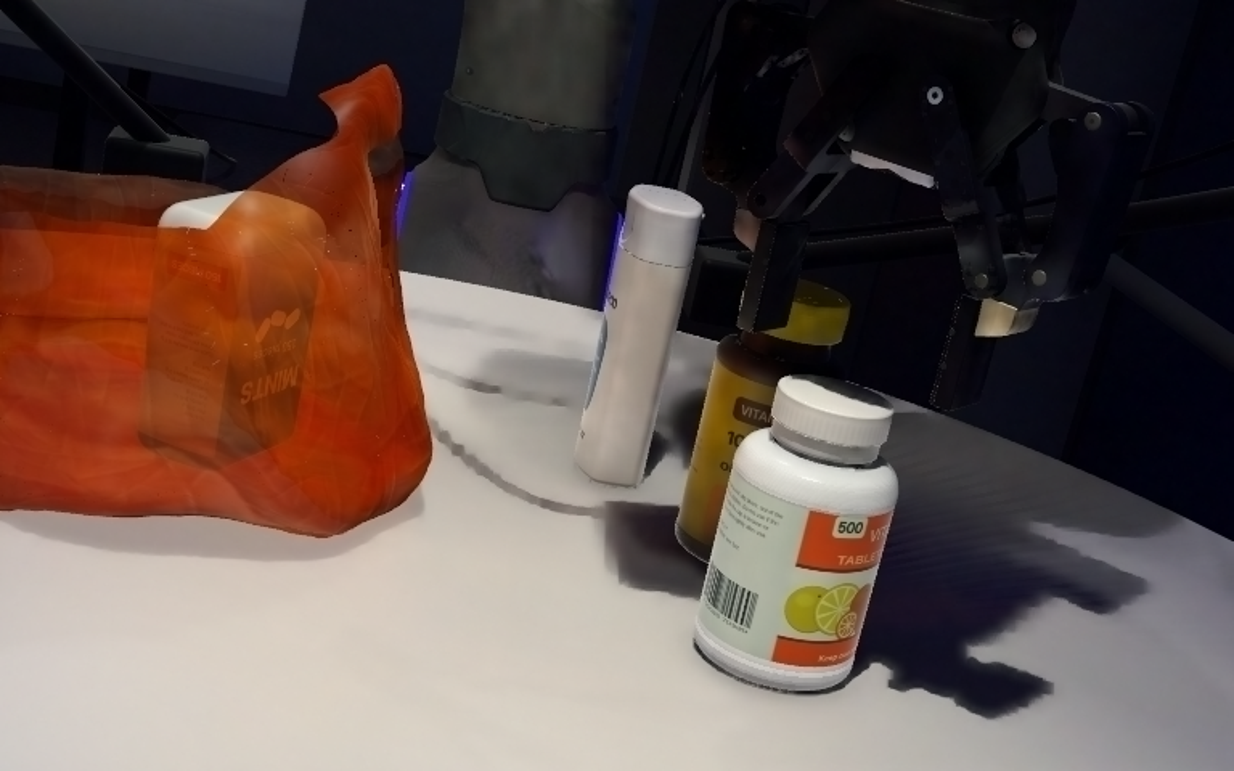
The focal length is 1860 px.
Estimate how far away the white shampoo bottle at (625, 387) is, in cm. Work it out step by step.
Actual span: about 9.5 cm
Edge pixels: (604, 483), (653, 262)
Apparent span = sqrt((653 - 604)^2 + (483 - 262)^2) = 226 px
Distance from the camera = focal length * actual span / apparent span = 1860 * 9.5 / 226 = 78.2 cm
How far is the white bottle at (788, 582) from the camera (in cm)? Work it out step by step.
Actual span: about 7.8 cm
Edge pixels: (763, 684), (820, 459)
Apparent span = sqrt((820 - 763)^2 + (684 - 459)^2) = 232 px
Distance from the camera = focal length * actual span / apparent span = 1860 * 7.8 / 232 = 62.5 cm
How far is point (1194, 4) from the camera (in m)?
2.393
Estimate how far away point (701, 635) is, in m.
0.628
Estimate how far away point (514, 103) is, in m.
1.170
